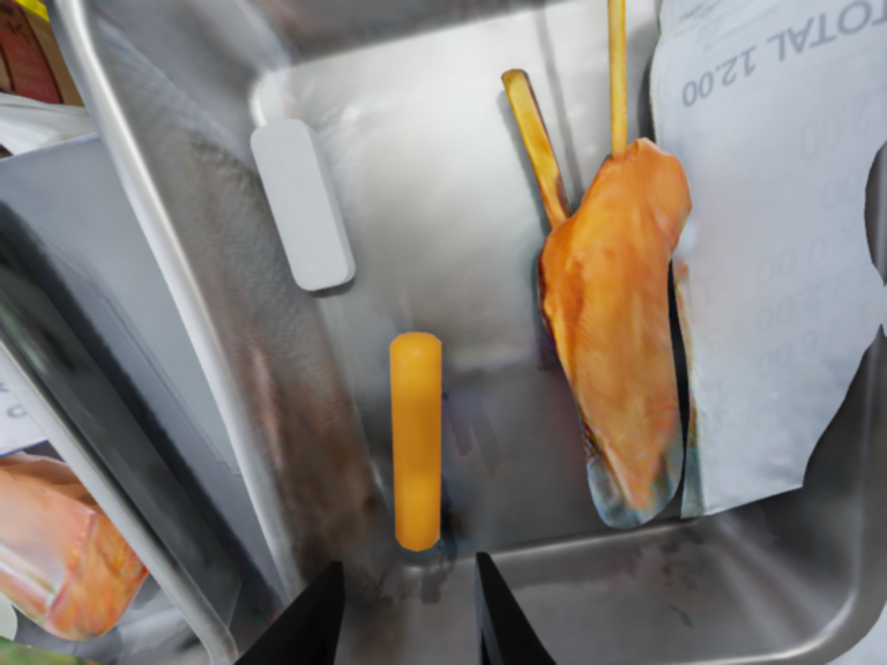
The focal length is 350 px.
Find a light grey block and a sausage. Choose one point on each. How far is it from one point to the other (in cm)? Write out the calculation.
Light grey block: pixel (292, 189), depth ≈ 12.2 cm
Sausage: pixel (417, 353), depth ≈ 12.7 cm
Offset across the image ≈ 7.3 cm
Depth offset = 12.7 - 12.2 = 0.5 cm
Total distance = √(offset across the image² + depth offset²) = √(7.3² + 0.5²) = 7.3 cm
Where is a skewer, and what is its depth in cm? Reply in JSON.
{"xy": [618, 44], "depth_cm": 9.3}
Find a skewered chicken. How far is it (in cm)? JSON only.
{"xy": [619, 330], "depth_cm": 12.4}
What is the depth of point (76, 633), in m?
0.154
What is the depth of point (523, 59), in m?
0.122
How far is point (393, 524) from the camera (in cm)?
17.1
